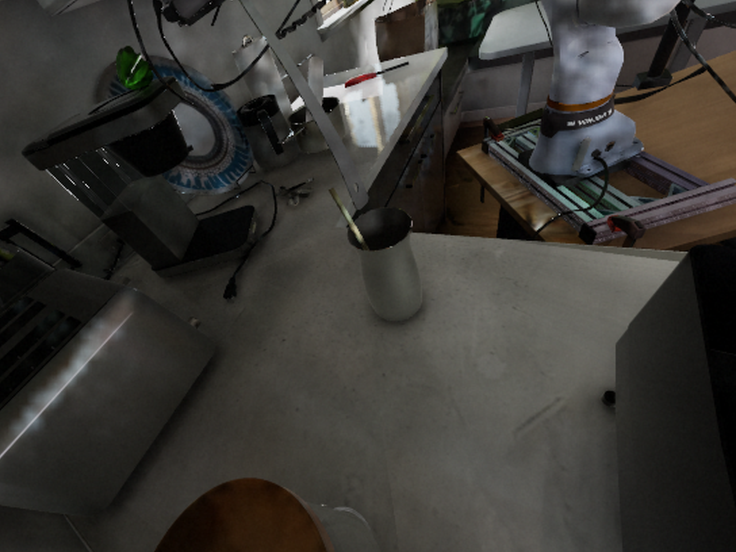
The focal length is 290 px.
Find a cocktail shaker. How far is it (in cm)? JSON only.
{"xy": [382, 267], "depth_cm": 36.9}
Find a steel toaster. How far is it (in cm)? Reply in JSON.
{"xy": [123, 368], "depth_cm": 38.6}
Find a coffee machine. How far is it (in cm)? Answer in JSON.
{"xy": [119, 163], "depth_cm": 58.6}
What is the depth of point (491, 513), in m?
0.287
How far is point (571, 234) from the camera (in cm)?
65.6
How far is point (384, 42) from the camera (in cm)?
137.4
